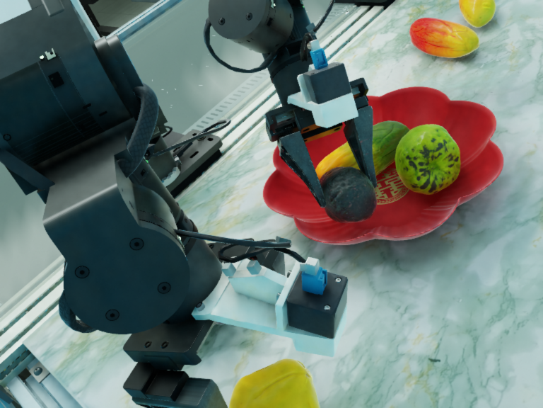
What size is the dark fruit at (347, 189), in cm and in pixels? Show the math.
Real span ~ 5.5 cm
Opposite edges: (344, 167), (353, 222)
Apparent span = sqrt((353 - 344)**2 + (222 - 167)**2) = 56 px
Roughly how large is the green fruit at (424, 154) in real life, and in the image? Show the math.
Real span ~ 6.9 cm
Opposite edges: (410, 129), (443, 188)
Apparent span = sqrt((443 - 410)**2 + (188 - 129)**2) = 68 px
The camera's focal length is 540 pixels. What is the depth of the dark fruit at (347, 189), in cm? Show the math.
Distance = focal length * real span / apparent span = 540 * 5.5 / 56 = 53.0 cm
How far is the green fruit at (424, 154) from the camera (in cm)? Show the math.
Distance = focal length * real span / apparent span = 540 * 6.9 / 68 = 54.8 cm
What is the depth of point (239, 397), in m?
0.401
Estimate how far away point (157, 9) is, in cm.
136.6
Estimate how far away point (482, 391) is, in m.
0.413
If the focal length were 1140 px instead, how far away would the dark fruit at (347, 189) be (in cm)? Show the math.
Distance = focal length * real span / apparent span = 1140 * 5.5 / 56 = 112.0 cm
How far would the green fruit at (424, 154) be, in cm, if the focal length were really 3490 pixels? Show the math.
Distance = focal length * real span / apparent span = 3490 * 6.9 / 68 = 354.1 cm
